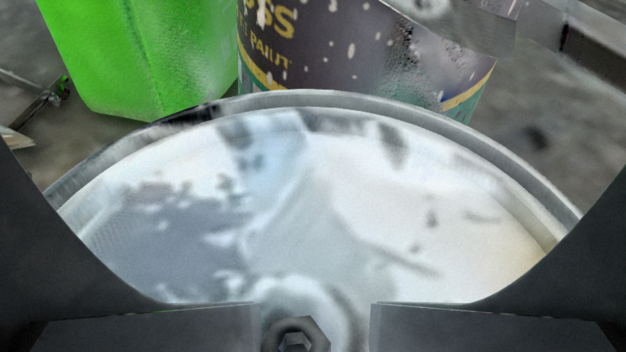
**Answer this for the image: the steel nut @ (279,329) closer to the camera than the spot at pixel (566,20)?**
Yes.

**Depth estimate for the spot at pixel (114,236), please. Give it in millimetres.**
The depth is 148 mm.

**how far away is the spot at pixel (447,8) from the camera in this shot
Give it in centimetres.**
Approximately 22.9 cm.

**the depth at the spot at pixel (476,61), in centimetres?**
The depth is 28.3 cm.

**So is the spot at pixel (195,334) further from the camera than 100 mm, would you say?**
No.

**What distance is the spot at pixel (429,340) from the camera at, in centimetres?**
Looks like 6.5 cm.

